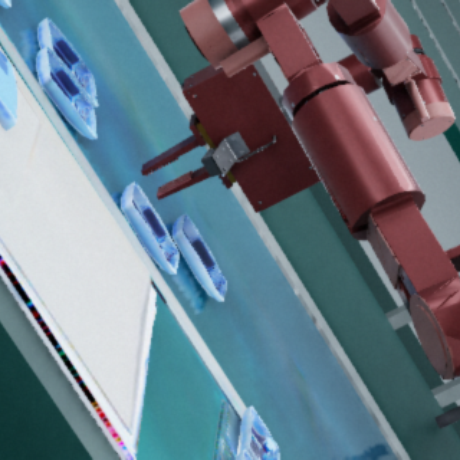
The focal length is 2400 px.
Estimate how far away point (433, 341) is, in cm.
204.3
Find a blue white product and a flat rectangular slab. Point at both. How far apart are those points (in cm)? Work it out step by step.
Blue white product: pixel (160, 242), depth ≈ 267.3 cm
Flat rectangular slab: pixel (9, 194), depth ≈ 221.9 cm
Gap in the image plane ≈ 13.5 cm
Depth gap = 267.3 - 221.9 = 45.4 cm
Distance = √(gap in the image plane² + depth gap²) = √(13.5² + 45.4²) = 47.4 cm
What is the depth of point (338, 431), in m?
3.045
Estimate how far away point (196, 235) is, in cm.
279.9
